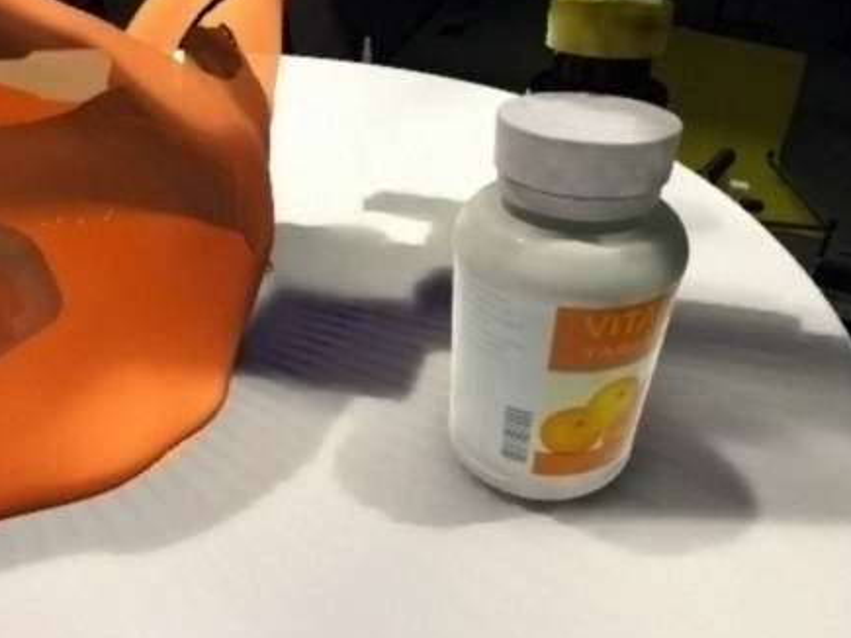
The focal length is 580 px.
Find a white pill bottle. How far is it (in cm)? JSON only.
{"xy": [535, 282], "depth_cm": 12.1}
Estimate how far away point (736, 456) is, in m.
0.181
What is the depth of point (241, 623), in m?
0.134
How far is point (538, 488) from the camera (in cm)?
15.8
